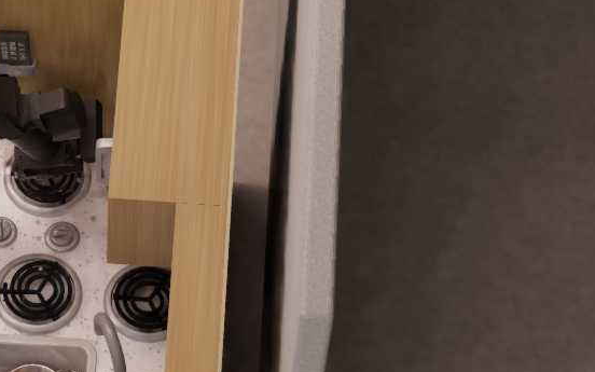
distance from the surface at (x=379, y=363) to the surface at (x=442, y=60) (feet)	2.1
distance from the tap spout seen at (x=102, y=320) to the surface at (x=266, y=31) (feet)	4.4
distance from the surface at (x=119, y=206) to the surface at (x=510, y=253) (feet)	4.4
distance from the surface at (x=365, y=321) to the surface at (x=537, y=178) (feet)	1.4
